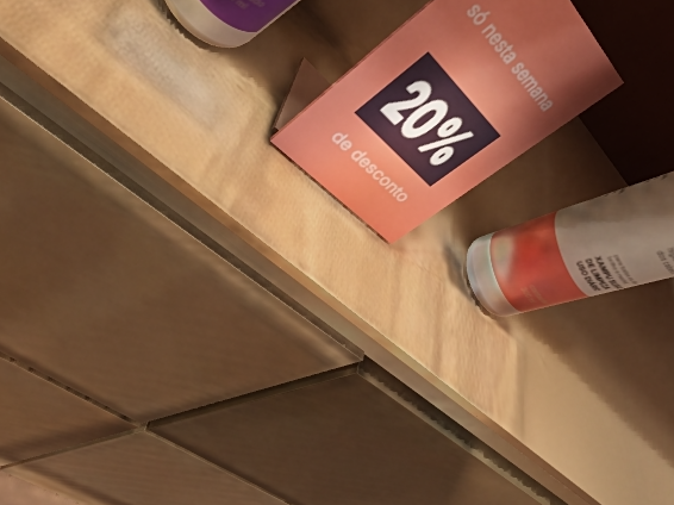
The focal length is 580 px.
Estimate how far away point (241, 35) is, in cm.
28.1
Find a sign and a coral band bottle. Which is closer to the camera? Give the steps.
Sign: pixel (474, 61), depth ≈ 27.8 cm
Coral band bottle: pixel (518, 267), depth ≈ 37.0 cm
Comparison: 27.8 < 37.0
Closer to the camera: sign
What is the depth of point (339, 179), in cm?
31.3
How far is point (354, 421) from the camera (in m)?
0.397
